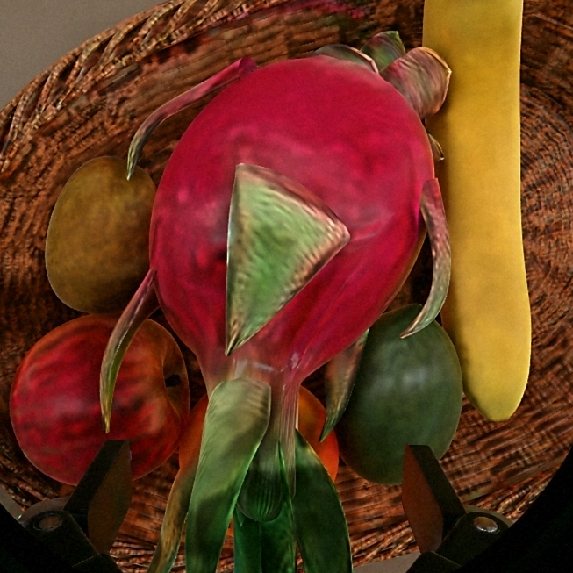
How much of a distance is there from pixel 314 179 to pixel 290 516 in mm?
99

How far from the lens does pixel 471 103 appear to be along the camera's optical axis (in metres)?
0.195

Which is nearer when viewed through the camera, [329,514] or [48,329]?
[329,514]

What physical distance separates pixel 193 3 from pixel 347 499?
0.225m

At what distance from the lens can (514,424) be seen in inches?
9.89

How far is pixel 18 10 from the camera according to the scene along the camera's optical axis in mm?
247

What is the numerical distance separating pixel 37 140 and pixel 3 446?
0.422ft

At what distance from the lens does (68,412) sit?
0.187 meters

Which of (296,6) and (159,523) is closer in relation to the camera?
(296,6)

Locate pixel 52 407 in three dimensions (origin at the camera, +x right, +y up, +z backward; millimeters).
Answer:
(-88, -45, -188)

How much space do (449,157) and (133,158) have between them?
12.3 centimetres

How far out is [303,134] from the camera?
0.154 m

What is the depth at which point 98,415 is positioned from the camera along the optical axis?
0.187 metres

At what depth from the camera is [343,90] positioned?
0.165 meters

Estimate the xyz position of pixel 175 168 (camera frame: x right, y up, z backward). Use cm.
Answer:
(-3.7, 3.9, -16.7)

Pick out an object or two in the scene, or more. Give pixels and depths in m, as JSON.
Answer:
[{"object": "pink dragon fruit", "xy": [301, 248], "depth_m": 0.135}]

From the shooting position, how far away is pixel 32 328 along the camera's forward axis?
0.783 ft

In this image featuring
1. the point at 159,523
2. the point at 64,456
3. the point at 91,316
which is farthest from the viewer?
the point at 159,523
